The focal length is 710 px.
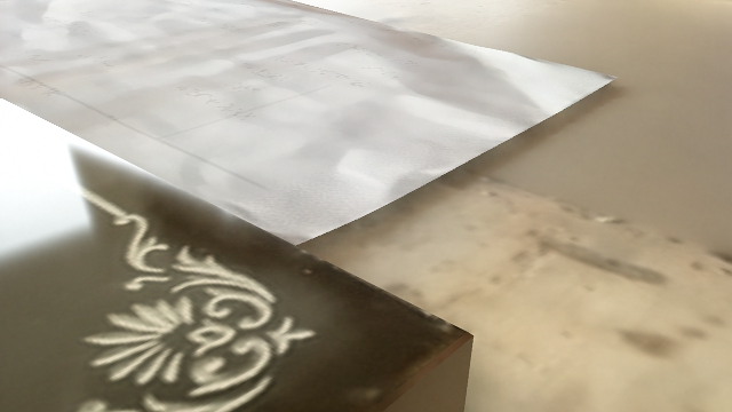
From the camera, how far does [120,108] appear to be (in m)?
0.24

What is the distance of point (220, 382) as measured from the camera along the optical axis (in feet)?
0.33

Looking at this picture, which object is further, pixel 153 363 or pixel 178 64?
pixel 178 64

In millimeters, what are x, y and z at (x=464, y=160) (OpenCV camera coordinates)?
(30, -14, 214)

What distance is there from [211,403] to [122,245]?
0.155 feet

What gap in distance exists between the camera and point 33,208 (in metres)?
0.14

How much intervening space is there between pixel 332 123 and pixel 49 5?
0.693 ft

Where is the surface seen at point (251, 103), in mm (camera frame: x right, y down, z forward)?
(-41, -36, 253)

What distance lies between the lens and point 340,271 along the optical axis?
0.13m

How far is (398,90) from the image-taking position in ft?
0.89

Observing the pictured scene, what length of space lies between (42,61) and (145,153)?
0.362 ft

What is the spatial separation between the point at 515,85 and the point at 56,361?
217mm

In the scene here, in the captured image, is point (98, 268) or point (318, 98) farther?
point (318, 98)

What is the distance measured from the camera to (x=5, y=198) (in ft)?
0.49

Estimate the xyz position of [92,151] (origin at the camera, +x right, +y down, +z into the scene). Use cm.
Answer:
(-6.5, -1.3, 17.1)

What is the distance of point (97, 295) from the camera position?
119 mm

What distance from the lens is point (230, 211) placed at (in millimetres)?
179

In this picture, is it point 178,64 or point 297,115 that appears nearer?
point 297,115

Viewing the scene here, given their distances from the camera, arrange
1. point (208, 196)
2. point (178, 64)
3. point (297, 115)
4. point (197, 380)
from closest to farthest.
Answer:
1. point (197, 380)
2. point (208, 196)
3. point (297, 115)
4. point (178, 64)

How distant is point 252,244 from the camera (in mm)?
135

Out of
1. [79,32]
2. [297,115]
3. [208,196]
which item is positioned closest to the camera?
[208,196]

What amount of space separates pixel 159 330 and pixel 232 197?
0.258 feet

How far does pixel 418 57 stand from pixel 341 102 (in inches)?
2.67
